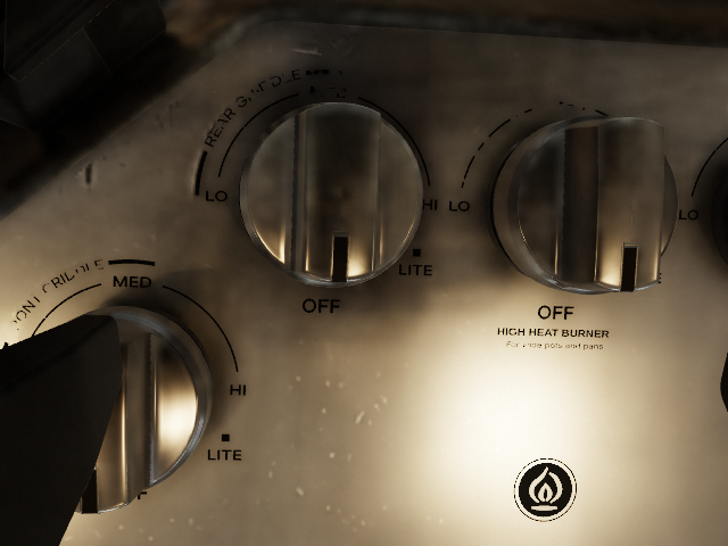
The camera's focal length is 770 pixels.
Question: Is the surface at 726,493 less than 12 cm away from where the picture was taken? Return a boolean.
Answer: False

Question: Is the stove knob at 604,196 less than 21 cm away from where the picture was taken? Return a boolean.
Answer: True

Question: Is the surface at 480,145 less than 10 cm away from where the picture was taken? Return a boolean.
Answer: False

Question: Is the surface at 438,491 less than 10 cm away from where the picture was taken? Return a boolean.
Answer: False

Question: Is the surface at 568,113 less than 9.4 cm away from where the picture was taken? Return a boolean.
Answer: False

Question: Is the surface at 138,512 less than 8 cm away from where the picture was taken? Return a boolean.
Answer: False

